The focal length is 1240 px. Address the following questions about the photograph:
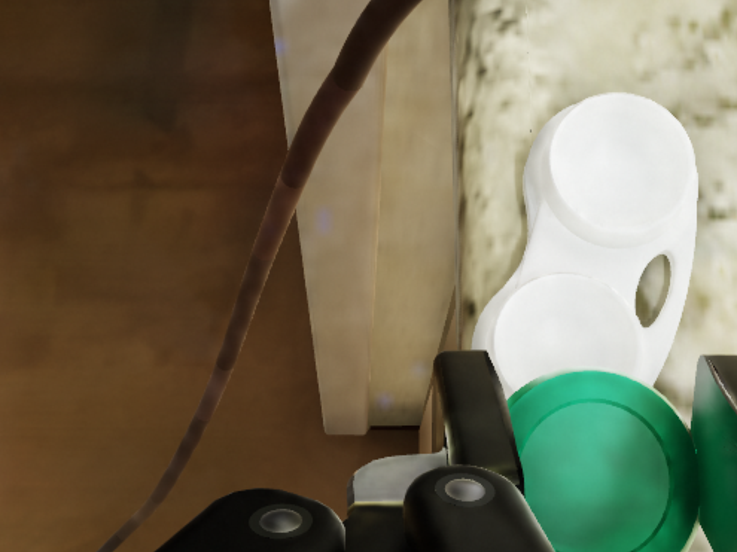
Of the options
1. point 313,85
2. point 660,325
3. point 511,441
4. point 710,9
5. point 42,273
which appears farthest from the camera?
point 42,273

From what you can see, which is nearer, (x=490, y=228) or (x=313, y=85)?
(x=490, y=228)

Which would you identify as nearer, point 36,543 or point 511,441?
point 511,441

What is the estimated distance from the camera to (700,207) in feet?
0.731

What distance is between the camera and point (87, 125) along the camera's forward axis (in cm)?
112.8

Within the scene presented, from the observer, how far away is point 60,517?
1.023 meters

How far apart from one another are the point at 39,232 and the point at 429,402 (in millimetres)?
441

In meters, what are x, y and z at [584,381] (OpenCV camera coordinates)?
(0.030, 0.015, 0.170)

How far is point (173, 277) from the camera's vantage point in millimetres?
1085

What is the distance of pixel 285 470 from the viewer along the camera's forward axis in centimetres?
103.6

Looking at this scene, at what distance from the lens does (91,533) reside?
101.9cm

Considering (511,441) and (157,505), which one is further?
(157,505)

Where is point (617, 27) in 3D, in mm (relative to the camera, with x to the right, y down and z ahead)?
(47, -47, 233)

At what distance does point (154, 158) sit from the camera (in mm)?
1119

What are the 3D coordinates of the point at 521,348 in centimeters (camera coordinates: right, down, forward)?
(2.6, 1.2, 20.9)

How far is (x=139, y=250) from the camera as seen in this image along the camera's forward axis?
3.584 feet

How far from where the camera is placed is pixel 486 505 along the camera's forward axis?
12.1 centimetres

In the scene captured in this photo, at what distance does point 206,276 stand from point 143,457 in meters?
0.166

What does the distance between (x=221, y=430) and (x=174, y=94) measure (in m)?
0.316

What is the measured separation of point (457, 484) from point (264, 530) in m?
0.020

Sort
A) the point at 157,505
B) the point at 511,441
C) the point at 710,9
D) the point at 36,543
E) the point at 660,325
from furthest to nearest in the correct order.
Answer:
the point at 36,543 > the point at 157,505 > the point at 710,9 > the point at 660,325 > the point at 511,441

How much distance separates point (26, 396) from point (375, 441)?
0.980 ft
